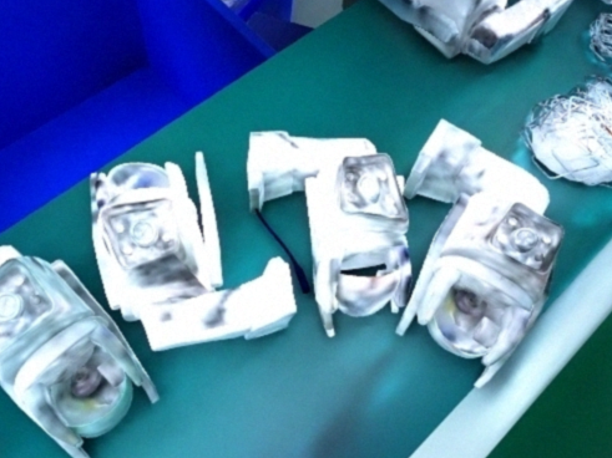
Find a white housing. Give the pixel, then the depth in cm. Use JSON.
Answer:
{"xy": [147, 260], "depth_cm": 42.8}

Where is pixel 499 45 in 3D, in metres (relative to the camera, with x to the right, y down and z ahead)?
(0.219, -0.209, 0.616)

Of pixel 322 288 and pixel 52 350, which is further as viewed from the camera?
pixel 322 288

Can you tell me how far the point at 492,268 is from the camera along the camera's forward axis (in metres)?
0.47

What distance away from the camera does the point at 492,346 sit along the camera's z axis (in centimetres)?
48.7

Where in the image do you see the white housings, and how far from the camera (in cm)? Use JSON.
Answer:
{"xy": [489, 286], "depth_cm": 47.4}

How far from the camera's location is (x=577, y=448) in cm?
49.8

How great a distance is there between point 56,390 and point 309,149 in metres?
0.32

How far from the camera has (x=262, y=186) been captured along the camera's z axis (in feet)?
1.74

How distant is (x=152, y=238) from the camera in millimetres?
429

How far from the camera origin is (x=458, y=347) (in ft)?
1.67

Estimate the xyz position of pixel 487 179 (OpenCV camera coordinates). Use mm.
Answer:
(177, -48, 526)

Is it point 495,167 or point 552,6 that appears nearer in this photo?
point 495,167

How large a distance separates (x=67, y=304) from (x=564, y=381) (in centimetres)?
45.7

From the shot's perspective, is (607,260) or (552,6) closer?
(607,260)

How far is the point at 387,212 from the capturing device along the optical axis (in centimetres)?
46.7

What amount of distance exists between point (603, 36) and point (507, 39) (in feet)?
0.58

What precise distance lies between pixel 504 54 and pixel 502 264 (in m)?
0.32

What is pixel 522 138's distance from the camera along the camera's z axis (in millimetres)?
627
